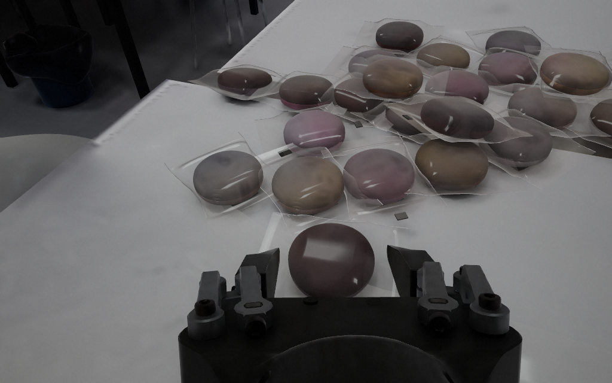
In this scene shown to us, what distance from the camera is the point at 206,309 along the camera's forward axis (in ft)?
0.38

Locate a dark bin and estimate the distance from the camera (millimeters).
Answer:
(63,67), 1624 millimeters

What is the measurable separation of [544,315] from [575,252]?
50mm

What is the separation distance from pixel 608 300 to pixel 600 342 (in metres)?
0.03

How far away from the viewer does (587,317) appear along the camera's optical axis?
21.3 cm

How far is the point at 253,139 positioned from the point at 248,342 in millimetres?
234

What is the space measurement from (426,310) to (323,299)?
1.39 inches

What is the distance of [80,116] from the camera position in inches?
66.27

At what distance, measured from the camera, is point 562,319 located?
21.3 centimetres

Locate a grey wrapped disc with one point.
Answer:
(233, 189)

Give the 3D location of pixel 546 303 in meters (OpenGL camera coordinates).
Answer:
(0.121, -0.056, -0.220)

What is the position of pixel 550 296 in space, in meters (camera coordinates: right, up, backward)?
(0.125, -0.054, -0.223)

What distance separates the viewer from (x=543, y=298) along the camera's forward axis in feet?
0.73

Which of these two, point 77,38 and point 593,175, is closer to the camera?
point 593,175

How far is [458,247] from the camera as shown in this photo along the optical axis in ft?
0.81

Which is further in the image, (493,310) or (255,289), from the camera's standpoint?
(255,289)

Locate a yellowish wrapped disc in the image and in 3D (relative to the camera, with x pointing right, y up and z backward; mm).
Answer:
[583, 76], at (191, 79, -301)

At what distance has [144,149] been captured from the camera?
33.1cm

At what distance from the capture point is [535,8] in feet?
1.56

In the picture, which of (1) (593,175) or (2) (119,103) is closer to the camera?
(1) (593,175)
